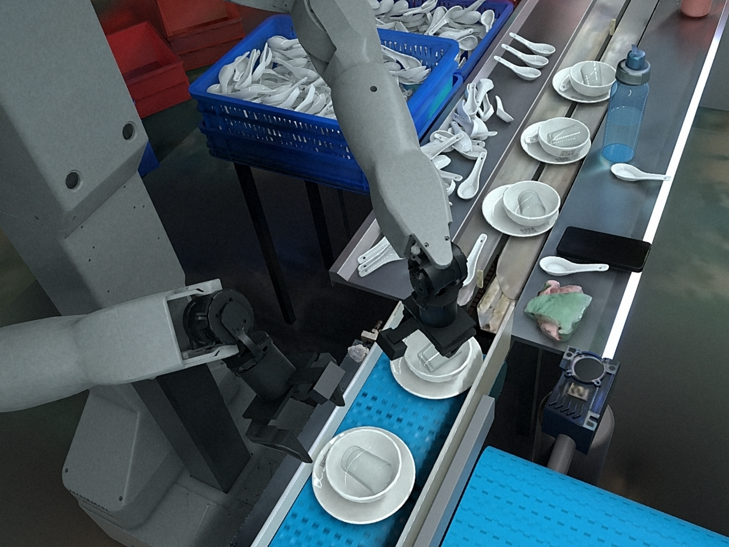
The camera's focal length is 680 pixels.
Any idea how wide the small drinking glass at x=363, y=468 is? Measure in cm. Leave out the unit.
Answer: 4.5
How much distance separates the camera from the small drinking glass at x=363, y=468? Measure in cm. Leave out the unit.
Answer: 99.5
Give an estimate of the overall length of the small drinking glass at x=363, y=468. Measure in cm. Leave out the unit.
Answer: 7.8
